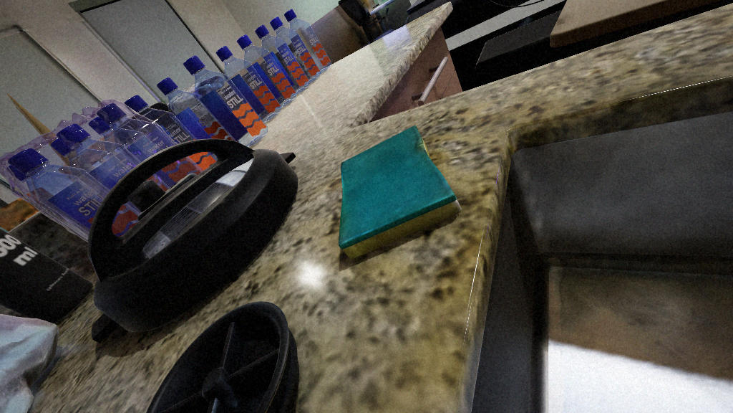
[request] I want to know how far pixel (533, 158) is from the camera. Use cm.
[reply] 21.7 centimeters.
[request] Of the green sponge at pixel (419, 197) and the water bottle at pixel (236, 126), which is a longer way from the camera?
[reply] The water bottle.
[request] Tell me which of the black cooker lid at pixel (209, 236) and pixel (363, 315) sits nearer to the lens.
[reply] Pixel (363, 315).
